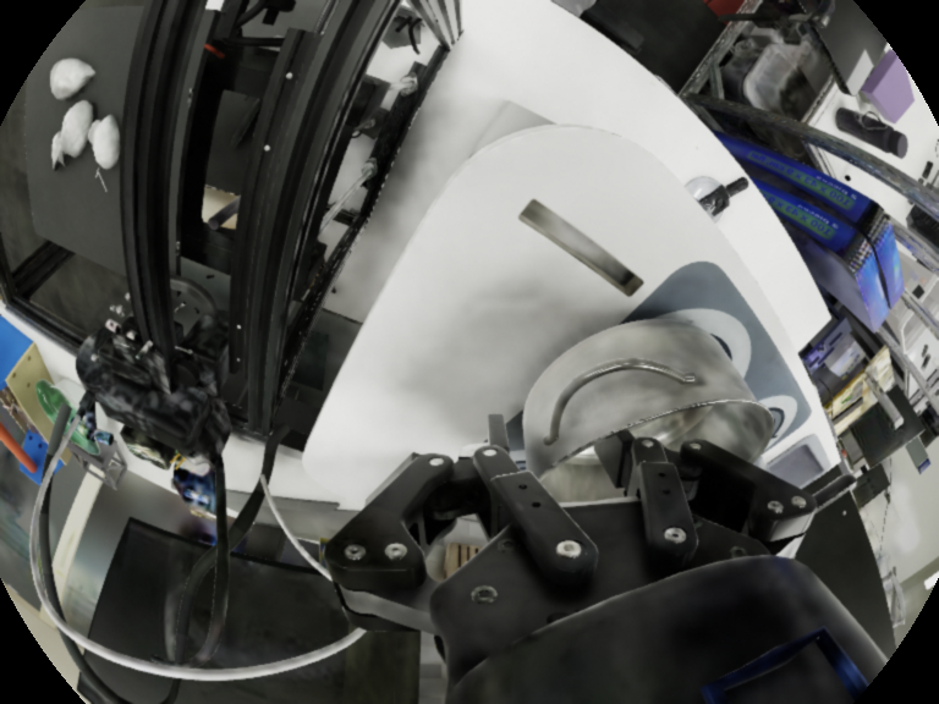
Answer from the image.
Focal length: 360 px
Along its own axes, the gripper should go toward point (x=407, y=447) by 0.078m to the left and 0.030m down.
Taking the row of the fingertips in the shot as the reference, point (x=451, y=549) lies below it.
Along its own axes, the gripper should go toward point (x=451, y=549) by 0.055m to the left and 0.134m down.
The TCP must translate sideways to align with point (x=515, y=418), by 0.015m to the left.
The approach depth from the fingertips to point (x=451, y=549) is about 0.059m.
